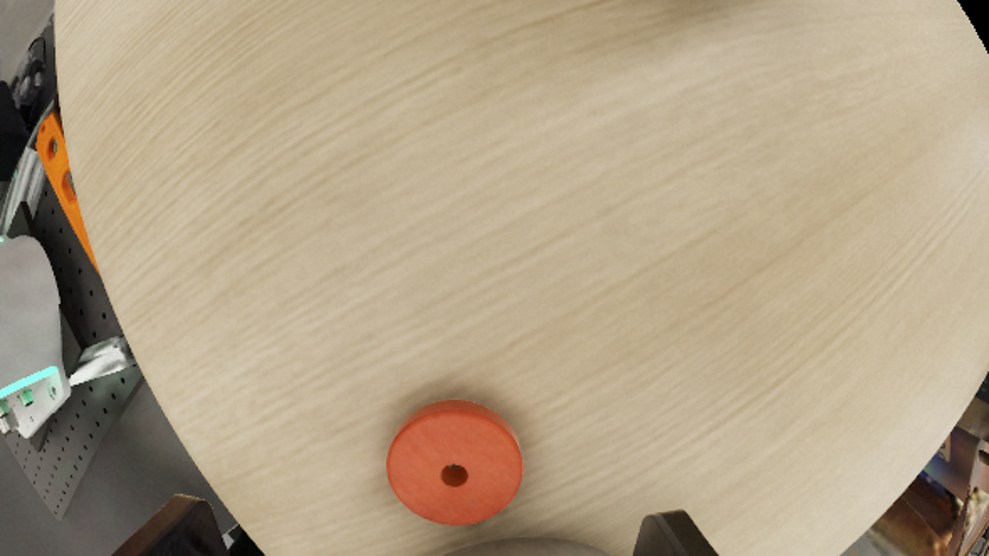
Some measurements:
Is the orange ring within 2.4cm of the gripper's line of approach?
Yes.
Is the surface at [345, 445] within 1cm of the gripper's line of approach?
No.
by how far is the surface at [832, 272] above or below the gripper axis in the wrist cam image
Up by 5.3cm.
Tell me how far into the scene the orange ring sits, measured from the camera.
10.2cm.
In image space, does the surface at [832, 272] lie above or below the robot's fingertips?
Above.
